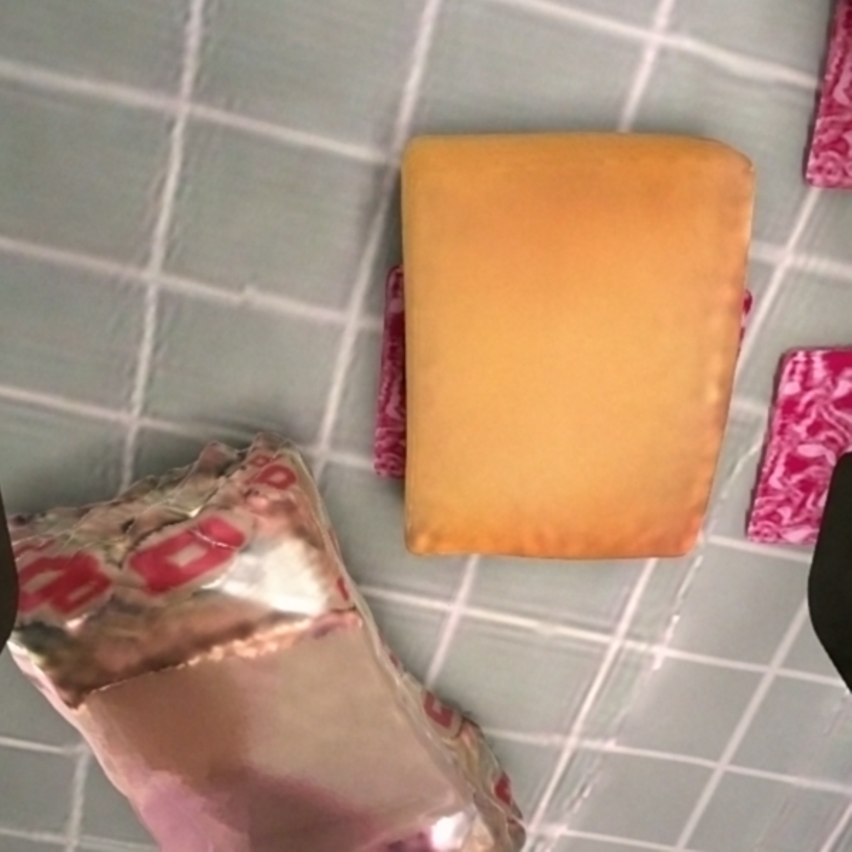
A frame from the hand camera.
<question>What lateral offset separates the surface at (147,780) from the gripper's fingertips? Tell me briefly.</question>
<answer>For the surface at (147,780): 0.066m to the left.</answer>
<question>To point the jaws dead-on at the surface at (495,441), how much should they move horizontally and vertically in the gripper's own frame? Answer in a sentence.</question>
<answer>Go 0.020m to the right and 0.043m down.</answer>
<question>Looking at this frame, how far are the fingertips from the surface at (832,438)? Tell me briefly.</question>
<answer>0.174m away.</answer>
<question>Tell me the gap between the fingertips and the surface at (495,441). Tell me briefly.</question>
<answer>0.105m in a straight line.</answer>
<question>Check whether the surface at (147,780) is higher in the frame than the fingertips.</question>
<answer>No.</answer>
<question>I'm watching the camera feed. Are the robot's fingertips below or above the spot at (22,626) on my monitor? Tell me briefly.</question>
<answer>In the photo, the robot's fingertips are above the spot at (22,626).</answer>
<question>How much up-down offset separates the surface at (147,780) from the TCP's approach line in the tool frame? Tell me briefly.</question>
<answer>Looks like 0.141m down.</answer>
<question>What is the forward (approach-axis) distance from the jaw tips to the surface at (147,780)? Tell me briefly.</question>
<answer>0.090m in the pointing direction.</answer>
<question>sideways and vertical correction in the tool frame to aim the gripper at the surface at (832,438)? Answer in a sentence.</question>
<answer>You'd move 0.108m to the right and 0.058m down.</answer>
